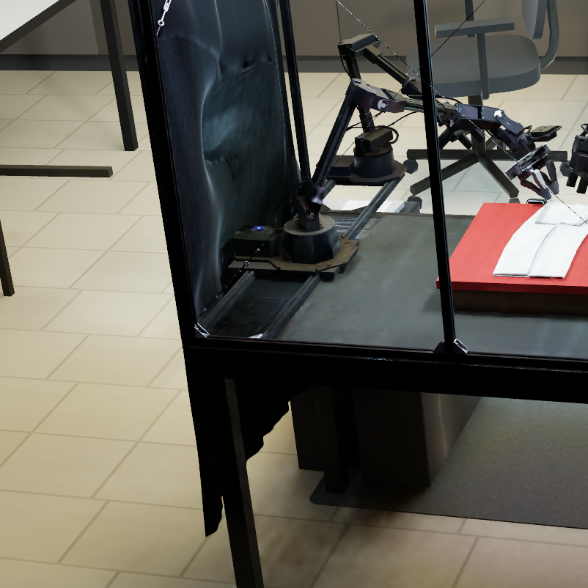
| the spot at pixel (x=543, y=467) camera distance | 5.0 m |
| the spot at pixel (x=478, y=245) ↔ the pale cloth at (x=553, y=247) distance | 0.2 m |
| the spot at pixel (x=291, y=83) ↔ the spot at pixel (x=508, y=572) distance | 1.3 m |
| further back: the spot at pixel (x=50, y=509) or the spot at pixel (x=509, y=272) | the spot at pixel (x=50, y=509) |
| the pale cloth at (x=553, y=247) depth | 4.3 m |
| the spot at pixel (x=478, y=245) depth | 4.3 m |
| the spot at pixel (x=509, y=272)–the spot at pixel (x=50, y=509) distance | 1.6 m |
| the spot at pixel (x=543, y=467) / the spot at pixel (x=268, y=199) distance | 1.1 m |
